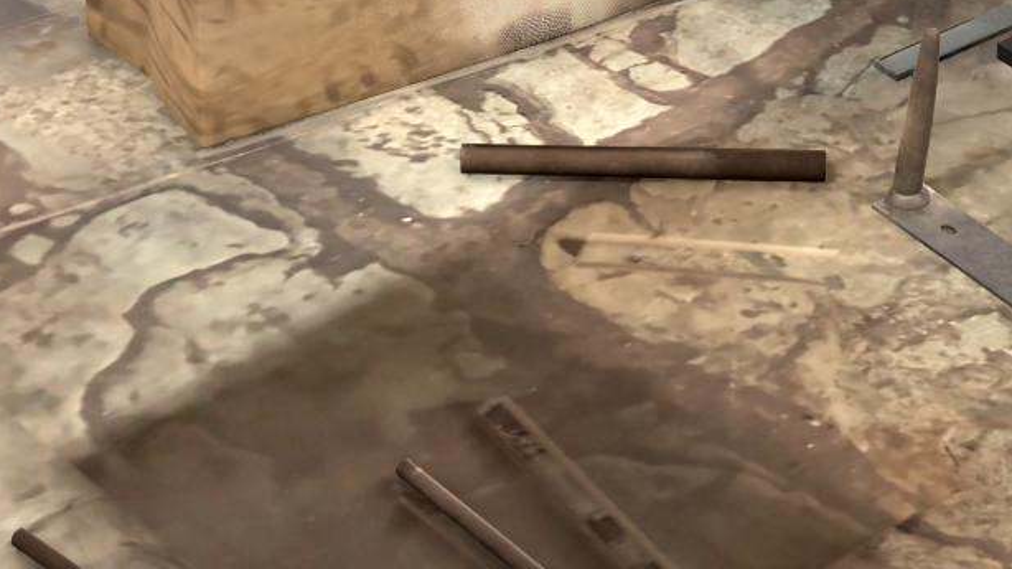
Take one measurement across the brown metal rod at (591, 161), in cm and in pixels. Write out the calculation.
Real size ≈ 24.8 cm
Opposite edges: (460, 159), (825, 166)
Apparent size = sqrt((825 - 460)^2 + (166 - 159)^2) = 365 px
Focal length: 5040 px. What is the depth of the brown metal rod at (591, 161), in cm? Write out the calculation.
Depth = focal length * real size / apparent size = 5040 * 24.8 / 365 = 342.4 cm
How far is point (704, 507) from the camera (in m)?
3.128
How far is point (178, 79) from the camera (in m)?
3.472
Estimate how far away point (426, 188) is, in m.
3.428
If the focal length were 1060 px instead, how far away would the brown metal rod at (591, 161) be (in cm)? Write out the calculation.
Depth = focal length * real size / apparent size = 1060 * 24.8 / 365 = 72.0 cm
